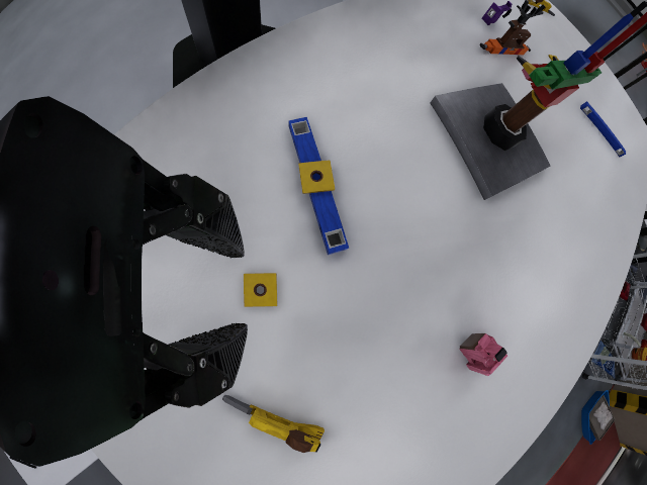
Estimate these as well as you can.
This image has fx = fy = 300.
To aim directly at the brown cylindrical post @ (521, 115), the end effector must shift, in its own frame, up.
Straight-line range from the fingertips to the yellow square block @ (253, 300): 4.1 cm.
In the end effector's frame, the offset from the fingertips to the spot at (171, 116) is 10.4 cm to the left, 17.1 cm up and 1.8 cm forward.
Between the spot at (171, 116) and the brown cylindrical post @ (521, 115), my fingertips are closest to the spot at (171, 116).
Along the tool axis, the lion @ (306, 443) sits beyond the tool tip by 2.2 cm.
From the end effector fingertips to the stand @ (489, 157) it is 27.7 cm.
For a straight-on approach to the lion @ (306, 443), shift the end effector 4.2 cm to the right and 12.3 cm down.
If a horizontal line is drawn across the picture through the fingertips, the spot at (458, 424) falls below it.
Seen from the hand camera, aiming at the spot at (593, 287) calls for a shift down.
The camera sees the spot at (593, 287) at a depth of 28.7 cm.
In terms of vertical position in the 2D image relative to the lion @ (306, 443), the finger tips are further up.
